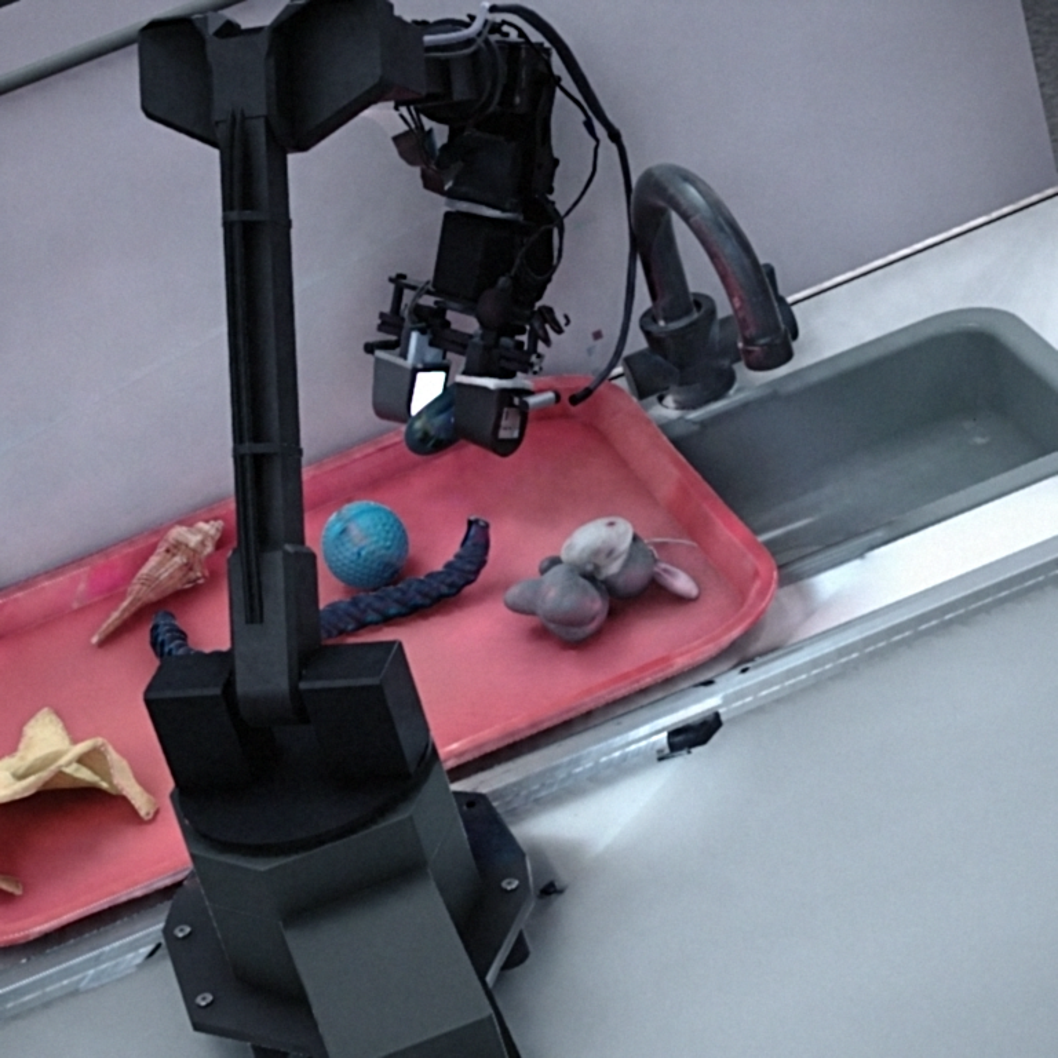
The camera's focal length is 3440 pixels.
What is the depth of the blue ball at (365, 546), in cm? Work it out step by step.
Actual size ≈ 4.1 cm
Opposite edges: (365, 501), (365, 589)
Size in pixels = 589 - 501 = 88 px
Distance from the camera = focal length × actual size / size in pixels = 3440 × 4.1 / 88 = 160.3 cm
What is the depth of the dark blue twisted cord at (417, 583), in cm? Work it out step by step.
Actual size ≈ 8.9 cm
Opposite edges: (328, 639), (490, 538)
Size in pixels = √((490 - 328)² + (639 - 538)²) = 191 px
Distance from the camera = focal length × actual size / size in pixels = 3440 × 8.9 / 191 = 160.3 cm
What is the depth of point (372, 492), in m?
1.718
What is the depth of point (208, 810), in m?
1.334
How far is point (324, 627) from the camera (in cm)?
159.9
